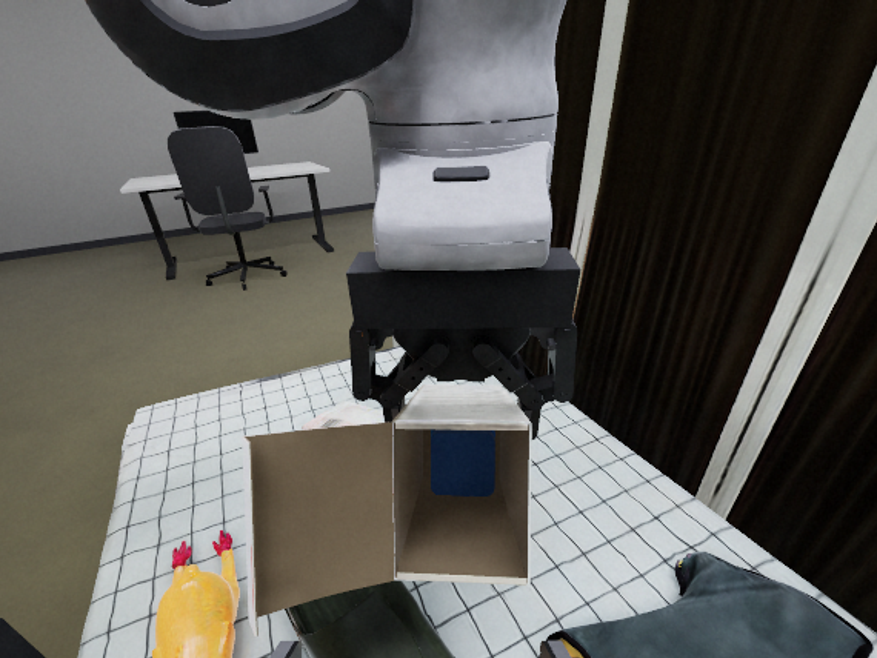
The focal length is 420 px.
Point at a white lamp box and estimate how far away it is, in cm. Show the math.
Position in the image: (368, 483)
Opposite edges: (246, 528), (530, 474)
Apparent size = √((530 − 246)² + (528 − 474)²) = 289 px
True size ≈ 17.1 cm
Depth = focal length × true size ÷ apparent size = 420 × 17.1 ÷ 289 = 24.9 cm
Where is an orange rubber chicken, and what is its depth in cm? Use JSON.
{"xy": [183, 632], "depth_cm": 36.6}
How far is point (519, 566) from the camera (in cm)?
27.0
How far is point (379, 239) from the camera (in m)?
0.148
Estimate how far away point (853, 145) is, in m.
0.452
